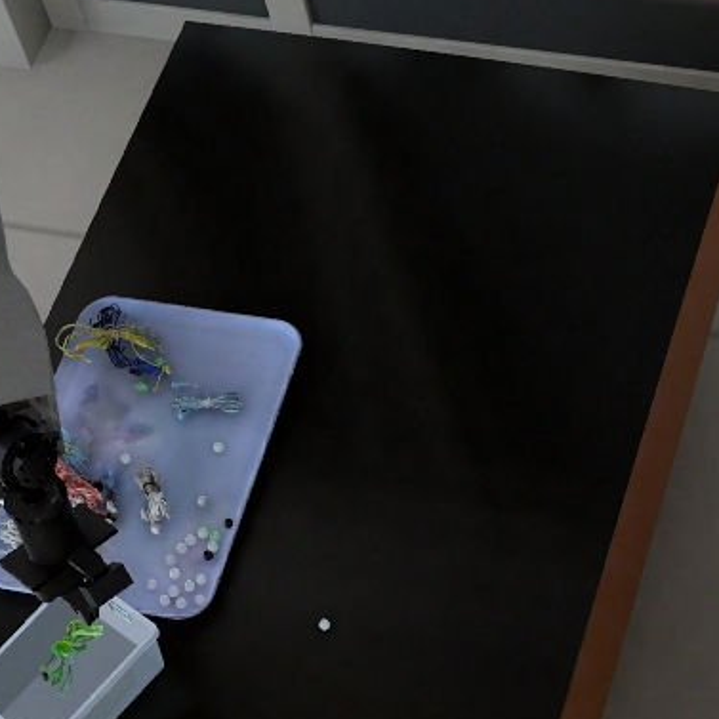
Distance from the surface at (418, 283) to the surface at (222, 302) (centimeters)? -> Around 22 centimetres.
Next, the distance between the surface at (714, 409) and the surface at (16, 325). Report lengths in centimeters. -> They're about 111 centimetres apart.
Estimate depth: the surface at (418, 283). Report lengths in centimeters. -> I'd say 282 centimetres.
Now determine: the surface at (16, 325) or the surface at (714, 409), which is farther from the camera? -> The surface at (714, 409), I'd say.
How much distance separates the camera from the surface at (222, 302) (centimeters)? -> Its depth is about 285 centimetres.
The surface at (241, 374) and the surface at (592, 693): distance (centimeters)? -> I'd say 51 centimetres.
